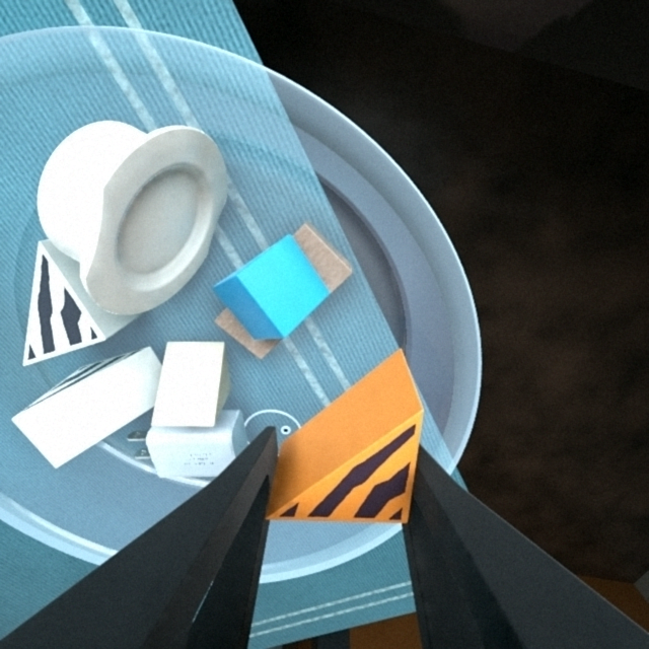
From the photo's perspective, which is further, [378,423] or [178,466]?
[178,466]

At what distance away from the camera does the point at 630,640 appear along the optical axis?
0.038 m

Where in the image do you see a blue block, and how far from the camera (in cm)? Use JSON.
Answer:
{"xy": [256, 296], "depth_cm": 11.2}

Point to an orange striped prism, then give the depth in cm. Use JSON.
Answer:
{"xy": [382, 434], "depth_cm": 7.7}

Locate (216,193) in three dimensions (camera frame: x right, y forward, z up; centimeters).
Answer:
(-4.2, 12.2, 5.1)

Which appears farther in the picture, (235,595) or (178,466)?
(178,466)

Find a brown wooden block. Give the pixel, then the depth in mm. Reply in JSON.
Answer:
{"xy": [336, 272], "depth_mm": 128}

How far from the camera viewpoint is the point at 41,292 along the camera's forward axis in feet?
0.387

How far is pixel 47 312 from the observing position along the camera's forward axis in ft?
0.398

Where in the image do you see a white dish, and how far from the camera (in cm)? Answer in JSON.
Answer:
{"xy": [127, 218], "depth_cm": 9.2}

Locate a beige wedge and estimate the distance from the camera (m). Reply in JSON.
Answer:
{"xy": [186, 400], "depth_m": 0.148}

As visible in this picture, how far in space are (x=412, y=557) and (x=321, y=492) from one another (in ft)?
0.098

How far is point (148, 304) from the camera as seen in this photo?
11.9 centimetres

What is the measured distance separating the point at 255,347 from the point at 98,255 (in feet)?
0.234

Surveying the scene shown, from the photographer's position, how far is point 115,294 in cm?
9.9

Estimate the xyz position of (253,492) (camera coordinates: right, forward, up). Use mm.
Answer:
(-18, 80, -42)

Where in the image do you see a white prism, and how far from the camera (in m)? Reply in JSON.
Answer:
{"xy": [78, 416], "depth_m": 0.143}

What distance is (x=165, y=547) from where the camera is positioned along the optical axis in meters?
0.053

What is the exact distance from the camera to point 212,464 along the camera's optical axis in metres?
0.161

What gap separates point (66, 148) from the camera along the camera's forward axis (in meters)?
0.085

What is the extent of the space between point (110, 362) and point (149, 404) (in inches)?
1.10

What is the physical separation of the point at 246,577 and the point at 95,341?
0.102 m

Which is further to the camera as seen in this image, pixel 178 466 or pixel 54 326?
pixel 178 466
